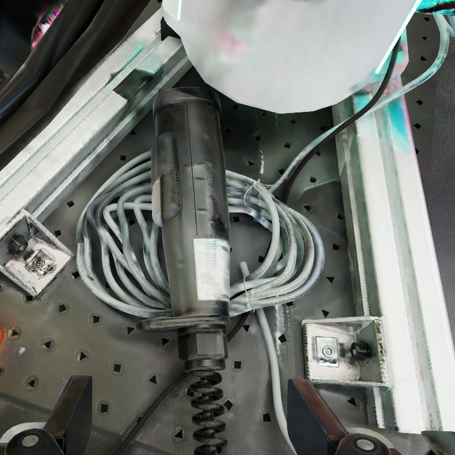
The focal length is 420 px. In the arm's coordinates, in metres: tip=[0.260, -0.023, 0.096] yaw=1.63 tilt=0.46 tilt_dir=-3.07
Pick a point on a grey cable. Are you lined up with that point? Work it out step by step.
Grey cable: at (286, 269)
Going straight down, the gripper lands at: (181, 389)
Offset right in the image ~ 0.068 m
Offset up in the image ~ 0.072 m
Image right, in the arm's axes = (cos(yaw), sin(yaw)) = (cos(1.63), sin(1.63)) = (-0.059, 0.998)
Image up, in the arm's axes = (-sin(yaw), cos(yaw)) = (-0.998, -0.059)
Move = offset right * image right + offset up * image up = 0.068 * (-0.059, 0.998) + 0.072 * (-0.998, -0.059) = (-0.076, 0.064) m
Target = tip + move = (0.260, -0.023) + (-0.076, 0.064) = (0.184, 0.041) m
Length of the move = sqrt((-0.076)**2 + 0.064**2) = 0.099 m
Lined up (within 0.02 m)? 0.099 >= 0.02, so no
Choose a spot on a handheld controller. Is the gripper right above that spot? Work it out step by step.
Handheld controller: at (196, 229)
Going straight down, the gripper lands at: (181, 389)
Offset right in the image ~ 0.009 m
Offset up in the image ~ 0.092 m
Image right, in the arm's axes = (cos(yaw), sin(yaw)) = (cos(1.63), sin(1.63)) = (-0.059, 0.998)
Image up, in the arm's axes = (-sin(yaw), cos(yaw)) = (-0.998, -0.059)
Move = offset right * image right + offset up * image up = 0.009 * (-0.059, 0.998) + 0.092 * (-0.998, -0.059) = (-0.092, 0.004) m
Target = tip + move = (0.260, -0.023) + (-0.092, 0.004) = (0.168, -0.019) m
Length of the move = sqrt((-0.092)**2 + 0.004**2) = 0.092 m
Lined up (within 0.02 m)? 0.092 >= 0.02, so no
